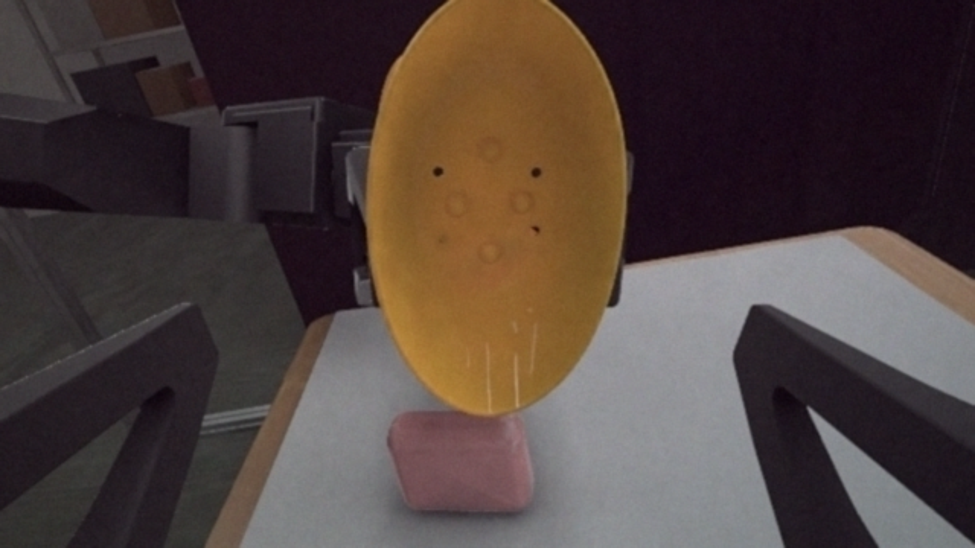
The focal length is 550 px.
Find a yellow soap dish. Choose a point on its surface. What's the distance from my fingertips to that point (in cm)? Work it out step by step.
Where the fingertips would meet: pixel (475, 330), depth ~ 10.2 cm
Yellow soap dish: pixel (486, 314), depth ~ 20.5 cm
Ahead = object depth - fingertip depth = 20.5 - 10.2 = 10.3 cm
Right of the fingertips ~ 0.2 cm
Down from the fingertips ~ 0.5 cm
Straight-line distance = sqrt(ahead**2 + right**2 + down**2) = sqrt(10.3**2 + 0.2**2 + 0.5**2) = 10.3 cm
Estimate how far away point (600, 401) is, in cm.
38.0
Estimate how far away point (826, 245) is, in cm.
50.6
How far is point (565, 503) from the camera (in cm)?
31.3
